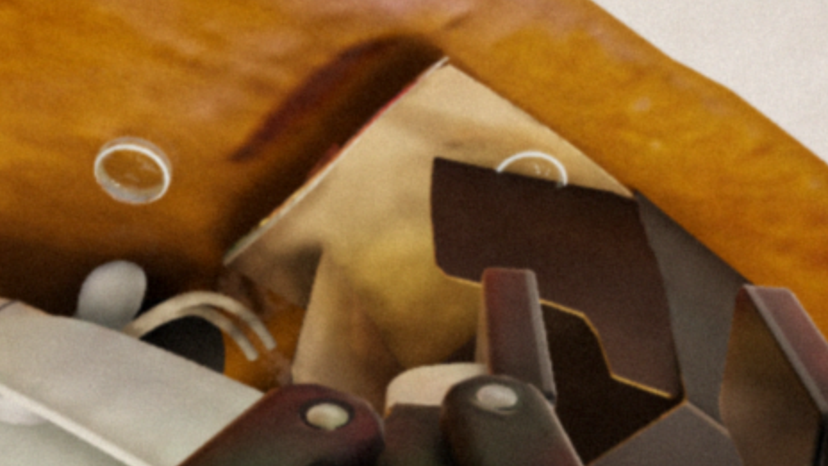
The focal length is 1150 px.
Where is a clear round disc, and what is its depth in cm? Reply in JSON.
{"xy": [527, 163], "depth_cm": 26.0}
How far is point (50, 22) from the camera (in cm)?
25.2
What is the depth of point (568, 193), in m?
0.262
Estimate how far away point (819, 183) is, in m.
0.266
